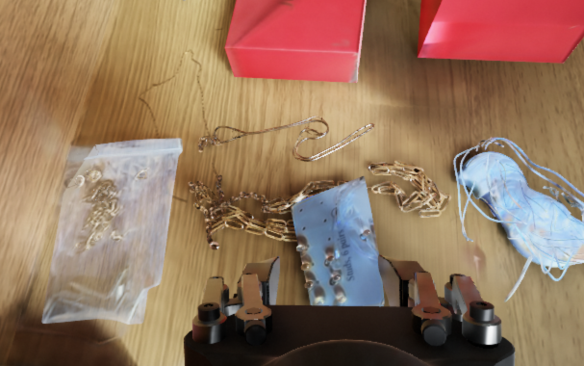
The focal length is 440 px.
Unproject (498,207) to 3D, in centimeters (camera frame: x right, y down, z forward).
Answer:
(12.3, 1.4, 27.1)

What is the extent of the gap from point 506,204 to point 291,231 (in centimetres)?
13.0

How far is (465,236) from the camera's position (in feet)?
0.888

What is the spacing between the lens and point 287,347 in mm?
124

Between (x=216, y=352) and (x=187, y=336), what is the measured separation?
0.55 inches

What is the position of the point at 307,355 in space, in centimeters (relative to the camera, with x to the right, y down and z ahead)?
(0.3, 3.8, 9.9)

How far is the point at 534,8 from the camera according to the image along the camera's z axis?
26.9 cm

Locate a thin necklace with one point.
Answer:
(204, 139)

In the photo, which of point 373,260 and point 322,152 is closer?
point 373,260

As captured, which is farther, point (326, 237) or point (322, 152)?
point (322, 152)

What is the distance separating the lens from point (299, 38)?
0.306 m

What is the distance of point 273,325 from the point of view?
138 millimetres

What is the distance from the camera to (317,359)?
95 millimetres

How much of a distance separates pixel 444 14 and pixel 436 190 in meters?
0.112

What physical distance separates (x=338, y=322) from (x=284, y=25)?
232 millimetres

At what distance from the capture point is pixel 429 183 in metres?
0.290

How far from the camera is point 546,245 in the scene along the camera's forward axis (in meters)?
0.251

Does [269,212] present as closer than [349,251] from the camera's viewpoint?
No
